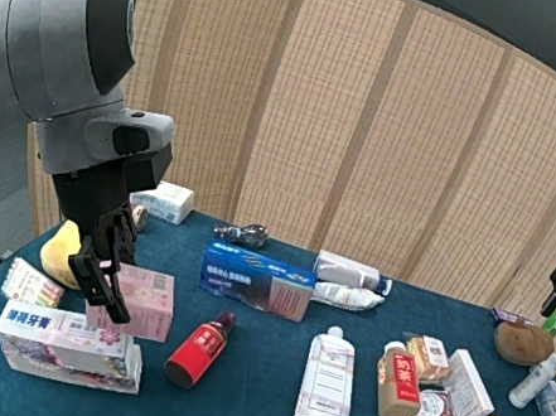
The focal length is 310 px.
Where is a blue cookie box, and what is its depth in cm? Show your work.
Location: (220, 266)
Endpoints: (201, 261), (309, 299)
Size in pixels = sqrt((309 - 201)**2 + (299 - 261)**2) = 114 px
True size ~ 21.1 cm
Depth = focal length * true size / size in pixels = 310 * 21.1 / 114 = 57.4 cm
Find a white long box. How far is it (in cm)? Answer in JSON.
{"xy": [100, 381], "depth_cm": 31.4}
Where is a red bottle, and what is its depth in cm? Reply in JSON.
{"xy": [185, 364], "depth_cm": 37.2}
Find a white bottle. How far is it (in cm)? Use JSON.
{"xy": [327, 352], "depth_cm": 50.4}
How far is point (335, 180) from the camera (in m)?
1.442
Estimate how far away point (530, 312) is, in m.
1.251
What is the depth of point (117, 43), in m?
0.121
